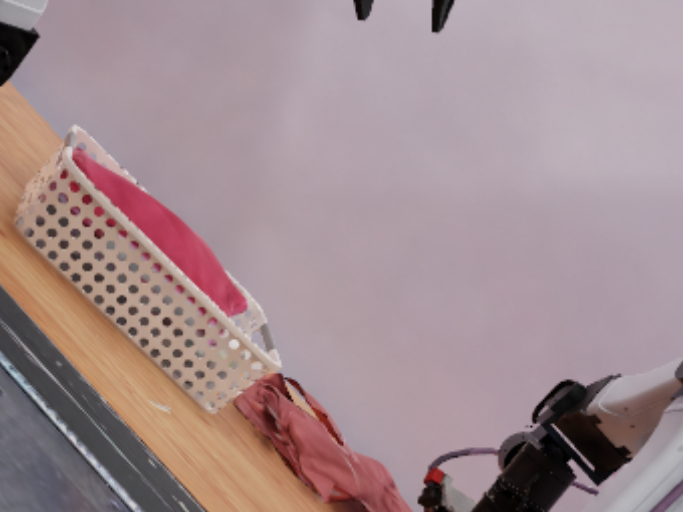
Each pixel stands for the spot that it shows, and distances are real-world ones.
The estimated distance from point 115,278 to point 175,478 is 0.8 feet.
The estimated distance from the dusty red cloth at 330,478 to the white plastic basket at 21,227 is 1.4 feet.
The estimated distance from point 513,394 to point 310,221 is 1.1 feet.
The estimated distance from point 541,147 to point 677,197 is 0.6 feet.
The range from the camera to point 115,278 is 3.7 feet.
